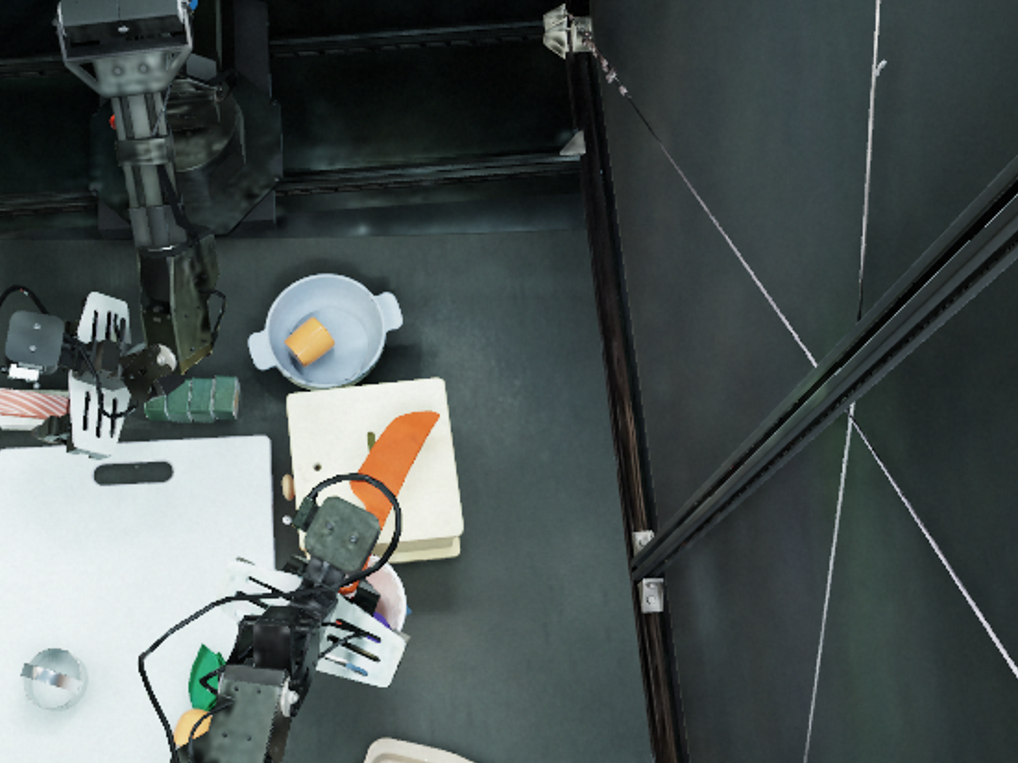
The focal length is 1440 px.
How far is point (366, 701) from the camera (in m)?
1.37
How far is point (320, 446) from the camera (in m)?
1.34
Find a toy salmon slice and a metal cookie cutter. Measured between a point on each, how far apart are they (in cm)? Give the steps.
Toy salmon slice: at (36, 401), depth ≈ 145.0 cm
Metal cookie cutter: at (61, 682), depth ≈ 131.9 cm
Gap in the image plane ≈ 25.3 cm
Depth gap = 145.0 - 131.9 = 13.1 cm
Distance = √(gap in the image plane² + depth gap²) = √(25.3² + 13.1²) = 28.5 cm
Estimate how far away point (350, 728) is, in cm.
136.3
